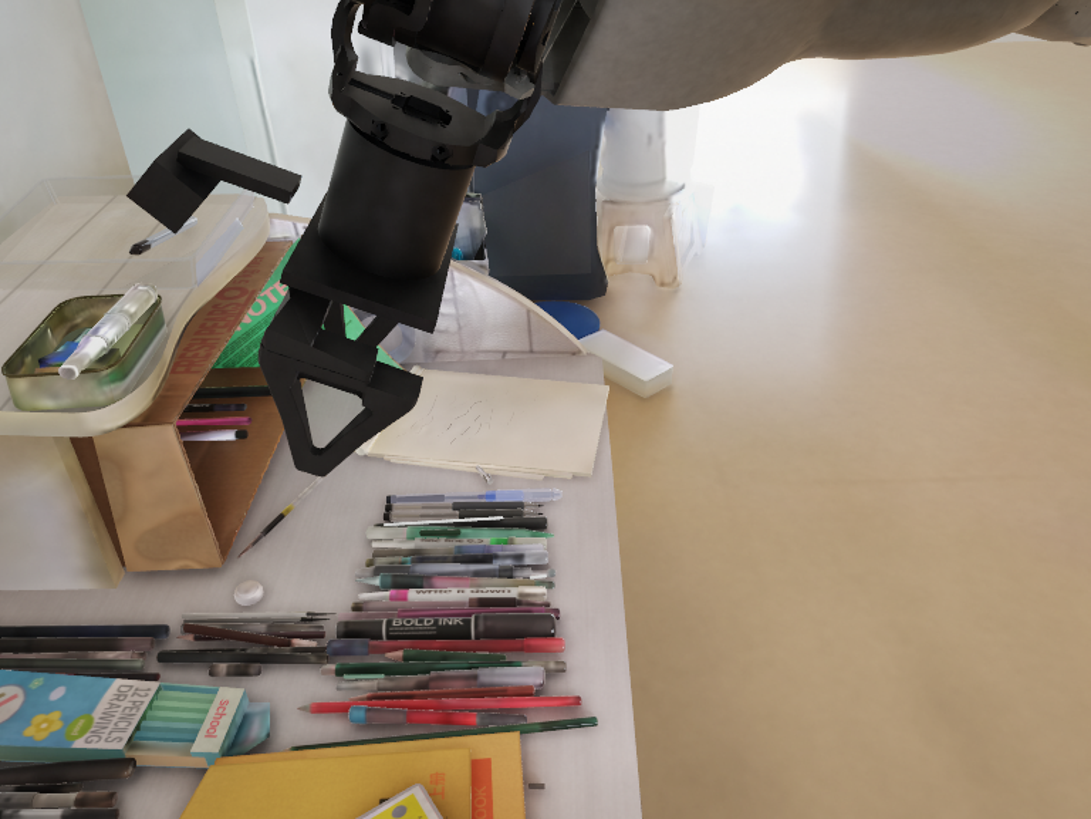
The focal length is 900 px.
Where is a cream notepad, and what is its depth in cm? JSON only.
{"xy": [509, 434], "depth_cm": 77.5}
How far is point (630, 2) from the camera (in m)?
0.343
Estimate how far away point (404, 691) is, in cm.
55.9
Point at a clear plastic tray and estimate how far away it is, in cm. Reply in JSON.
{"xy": [132, 273], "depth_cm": 65.2}
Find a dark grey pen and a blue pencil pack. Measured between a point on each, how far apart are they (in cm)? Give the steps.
Dark grey pen: at (478, 514), depth ≈ 68.8 cm
Blue pencil pack: at (95, 727), depth ≈ 53.0 cm
Offset across the image ≈ 23.7 cm
Depth offset = 68.8 − 53.0 = 15.8 cm
Total distance = √(offset across the image² + depth offset²) = √(23.7² + 15.8²) = 28.5 cm
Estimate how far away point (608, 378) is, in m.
2.177
